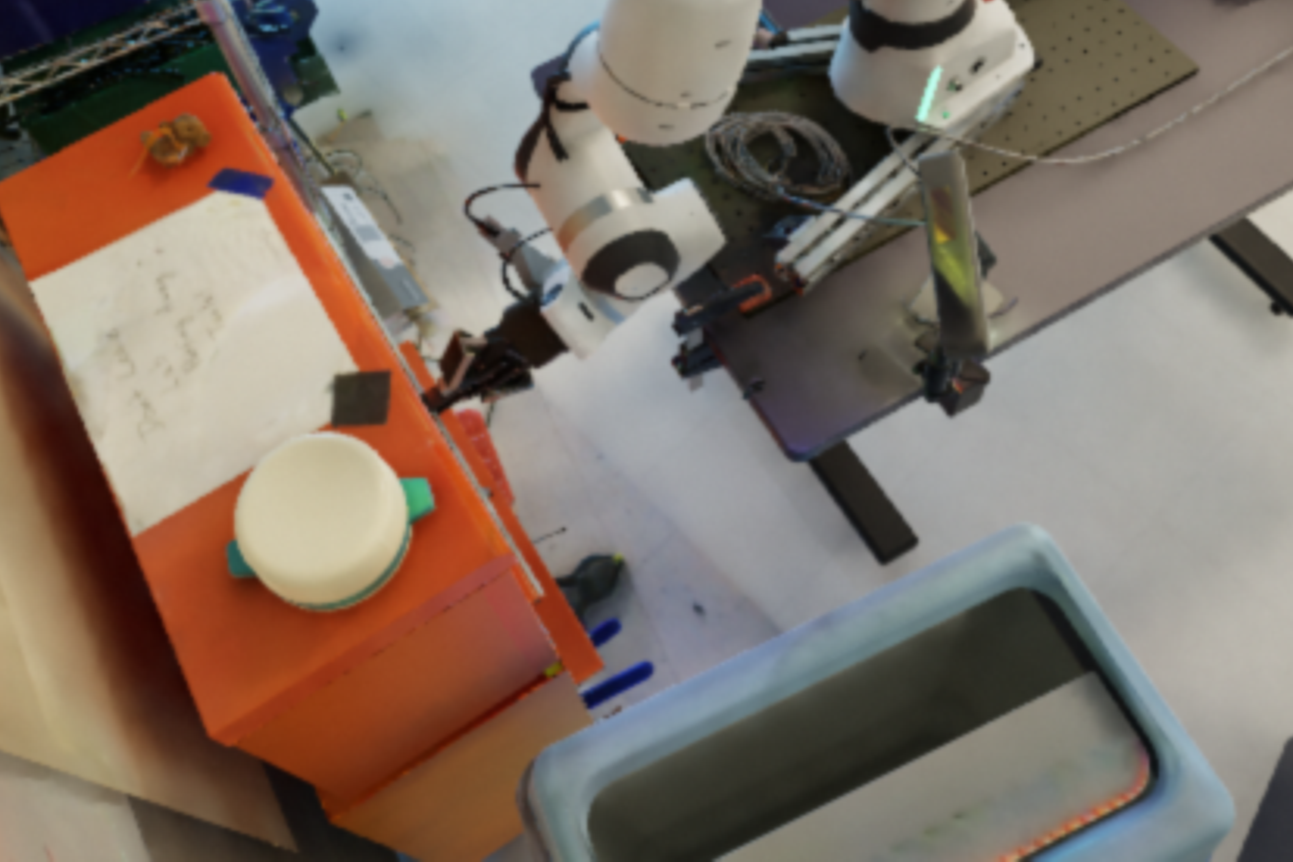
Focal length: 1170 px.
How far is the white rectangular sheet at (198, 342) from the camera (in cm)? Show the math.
Physical span ≈ 21.9 cm
Edge pixels: (74, 398), (315, 291)
Span in pixels = sqrt((315 - 74)^2 + (398 - 291)^2) = 264 px
Distance from the camera = focal length * physical span / span in pixels = 1170 * 21.9 / 264 = 97.1 cm
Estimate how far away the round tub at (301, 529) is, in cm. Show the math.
Physical span ≈ 12.5 cm
Edge pixels: (287, 601), (365, 444)
Span in pixels = sqrt((365 - 287)^2 + (601 - 444)^2) = 175 px
Distance from the camera = focal length * physical span / span in pixels = 1170 * 12.5 / 175 = 83.6 cm
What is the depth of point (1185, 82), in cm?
134.0
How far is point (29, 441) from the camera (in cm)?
107.7
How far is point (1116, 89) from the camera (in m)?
1.330
